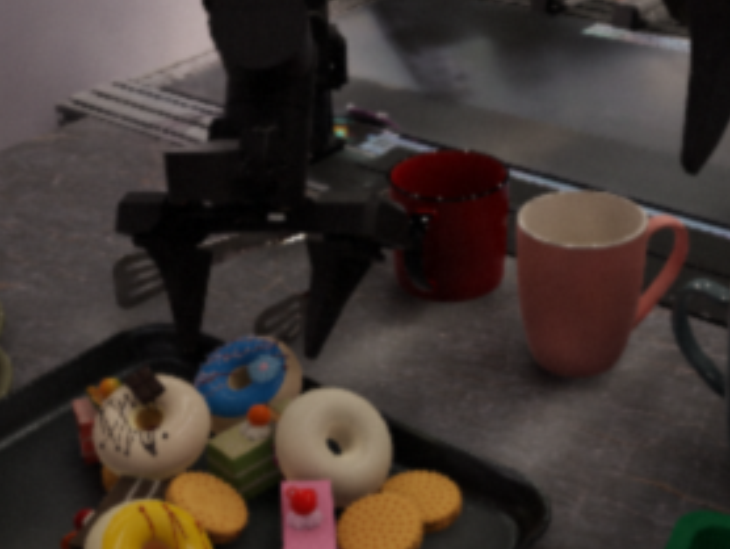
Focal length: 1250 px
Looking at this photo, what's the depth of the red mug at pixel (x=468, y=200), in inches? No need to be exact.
35 inches
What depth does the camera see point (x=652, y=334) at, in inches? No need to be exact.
34 inches
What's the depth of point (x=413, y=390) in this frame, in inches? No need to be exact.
32 inches
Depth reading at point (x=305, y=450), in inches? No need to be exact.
27 inches
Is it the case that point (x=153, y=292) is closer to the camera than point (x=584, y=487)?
nope
